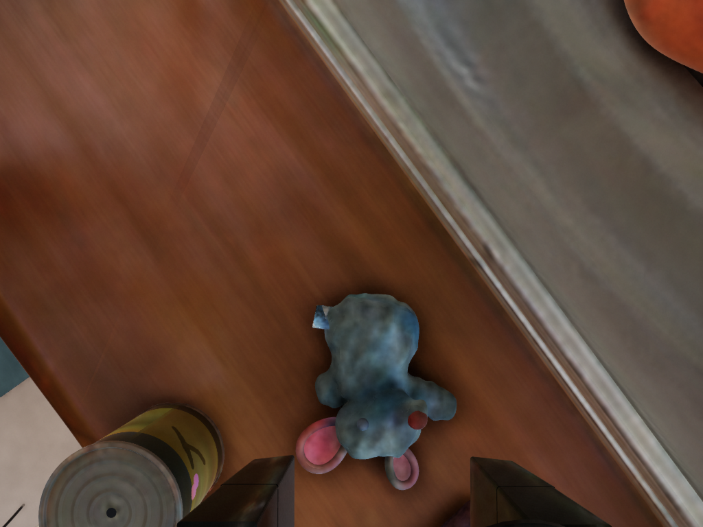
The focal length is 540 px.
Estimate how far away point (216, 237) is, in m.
0.223
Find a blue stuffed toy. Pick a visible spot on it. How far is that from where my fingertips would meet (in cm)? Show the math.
Where the fingertips would meet: at (381, 494), depth ≈ 15.0 cm
Blue stuffed toy: at (388, 408), depth ≈ 19.5 cm
Ahead = object depth − fingertip depth = 19.5 − 15.0 = 4.5 cm
Right of the fingertips ≈ 0.5 cm
Down from the fingertips ≈ -1.2 cm
Distance = √(ahead² + right² + down²) = √(4.5² + 0.5² + (-1.2)²) = 4.7 cm
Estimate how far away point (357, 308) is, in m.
0.201
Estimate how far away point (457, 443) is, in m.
0.221
